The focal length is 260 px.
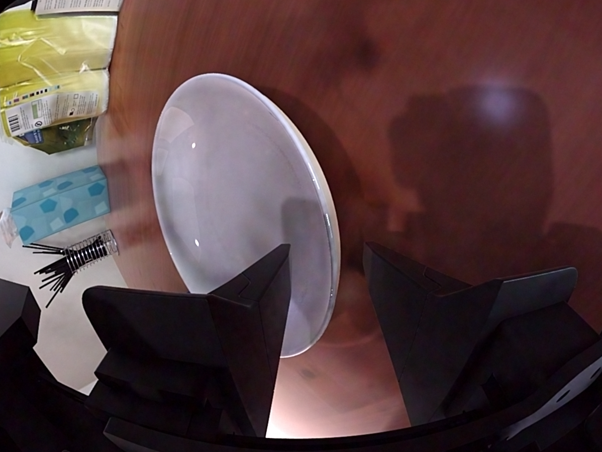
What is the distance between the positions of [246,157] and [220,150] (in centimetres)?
2.8

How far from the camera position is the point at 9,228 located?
336 mm

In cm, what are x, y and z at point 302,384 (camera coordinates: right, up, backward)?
(0.1, -15.4, -22.2)

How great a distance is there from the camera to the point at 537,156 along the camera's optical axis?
68 mm

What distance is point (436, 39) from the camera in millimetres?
77

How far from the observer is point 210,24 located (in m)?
0.147

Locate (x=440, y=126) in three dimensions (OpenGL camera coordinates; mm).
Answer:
(56, 40, -90)

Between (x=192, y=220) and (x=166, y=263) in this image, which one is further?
(x=166, y=263)

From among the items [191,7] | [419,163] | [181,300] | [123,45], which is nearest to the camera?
[181,300]

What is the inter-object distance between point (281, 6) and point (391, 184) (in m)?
0.117

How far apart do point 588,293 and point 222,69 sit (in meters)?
0.247

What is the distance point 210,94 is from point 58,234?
814 mm

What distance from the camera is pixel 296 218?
146mm

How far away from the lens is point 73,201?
44.3 cm

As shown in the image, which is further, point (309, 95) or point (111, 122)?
point (111, 122)

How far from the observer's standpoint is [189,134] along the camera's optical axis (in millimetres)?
169

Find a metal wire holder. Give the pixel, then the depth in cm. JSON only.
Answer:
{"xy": [110, 233], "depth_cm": 62.7}

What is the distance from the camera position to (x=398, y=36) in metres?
0.085

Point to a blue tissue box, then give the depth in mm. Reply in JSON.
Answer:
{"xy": [42, 206], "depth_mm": 372}
